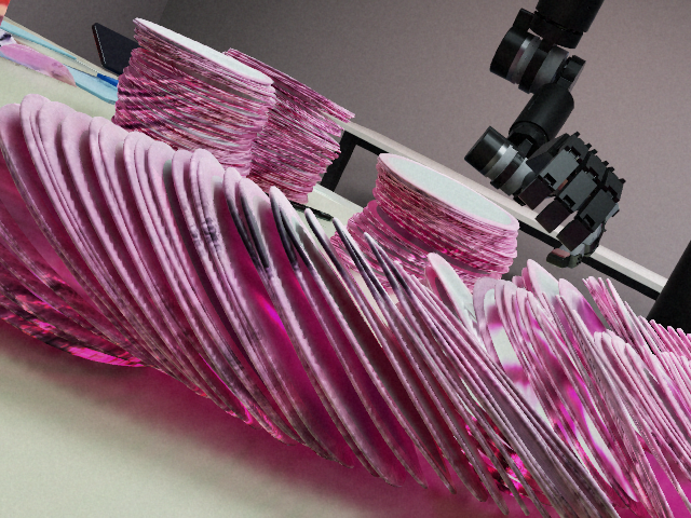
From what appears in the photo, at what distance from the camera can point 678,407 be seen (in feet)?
1.678

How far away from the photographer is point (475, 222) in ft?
2.712

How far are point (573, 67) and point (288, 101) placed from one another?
0.767 m

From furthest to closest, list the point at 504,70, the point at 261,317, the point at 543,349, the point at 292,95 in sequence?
the point at 504,70
the point at 292,95
the point at 543,349
the point at 261,317

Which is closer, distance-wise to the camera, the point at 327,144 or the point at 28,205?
the point at 28,205

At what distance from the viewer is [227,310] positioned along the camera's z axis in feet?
1.079

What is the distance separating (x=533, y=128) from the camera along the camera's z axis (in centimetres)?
149.4

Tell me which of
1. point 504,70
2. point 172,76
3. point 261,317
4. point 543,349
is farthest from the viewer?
point 504,70

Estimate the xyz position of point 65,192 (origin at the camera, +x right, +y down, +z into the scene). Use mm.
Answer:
(-109, -26, 328)

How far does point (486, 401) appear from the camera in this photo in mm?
335

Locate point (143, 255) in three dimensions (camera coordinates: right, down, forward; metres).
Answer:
(-0.078, -0.001, 0.329)

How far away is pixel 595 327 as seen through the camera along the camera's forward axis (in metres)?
0.756

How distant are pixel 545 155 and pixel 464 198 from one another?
358 millimetres

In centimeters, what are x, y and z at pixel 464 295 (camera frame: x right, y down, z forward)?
(8.4, 2.5, 60.1)

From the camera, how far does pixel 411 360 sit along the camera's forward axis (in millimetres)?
336

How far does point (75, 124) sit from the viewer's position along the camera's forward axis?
37.6 cm

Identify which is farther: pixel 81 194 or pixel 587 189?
pixel 587 189

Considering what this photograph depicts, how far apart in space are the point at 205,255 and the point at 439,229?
0.517 meters

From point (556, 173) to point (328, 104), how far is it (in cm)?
30.2

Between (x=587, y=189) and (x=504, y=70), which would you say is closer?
(x=587, y=189)

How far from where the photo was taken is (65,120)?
1.205ft

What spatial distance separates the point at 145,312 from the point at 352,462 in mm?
129

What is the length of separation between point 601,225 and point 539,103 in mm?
356
